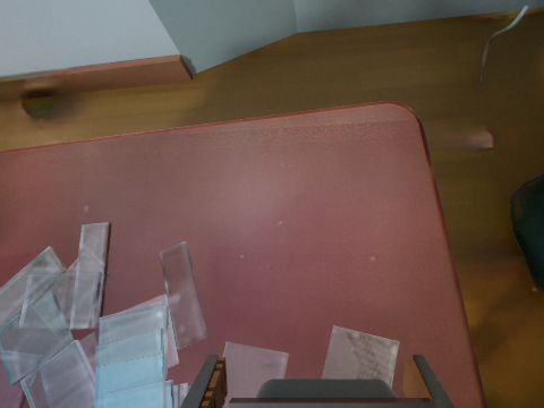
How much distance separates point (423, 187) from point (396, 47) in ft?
2.608

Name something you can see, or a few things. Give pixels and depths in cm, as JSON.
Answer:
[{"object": "clear rectangular plate", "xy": [92, 255], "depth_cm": 30.5}]

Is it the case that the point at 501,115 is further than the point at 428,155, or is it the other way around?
the point at 501,115

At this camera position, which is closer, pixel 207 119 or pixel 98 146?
pixel 98 146

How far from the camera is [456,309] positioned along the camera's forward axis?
0.829 ft

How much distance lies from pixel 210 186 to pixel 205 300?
9.8 cm

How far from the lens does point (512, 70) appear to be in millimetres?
851

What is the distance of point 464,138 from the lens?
822 mm

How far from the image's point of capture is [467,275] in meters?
0.733

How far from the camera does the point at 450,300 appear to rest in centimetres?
25.5

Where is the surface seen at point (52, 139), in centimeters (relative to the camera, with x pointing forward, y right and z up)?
(99.3, -57.8, 17.0)

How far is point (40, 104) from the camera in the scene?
1.029m

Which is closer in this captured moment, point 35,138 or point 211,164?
point 211,164

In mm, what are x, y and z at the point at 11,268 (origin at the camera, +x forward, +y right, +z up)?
(323, -221, -55)

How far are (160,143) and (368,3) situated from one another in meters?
0.805

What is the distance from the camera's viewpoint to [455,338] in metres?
0.247

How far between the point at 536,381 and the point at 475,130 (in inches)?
22.38

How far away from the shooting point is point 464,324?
0.816 ft
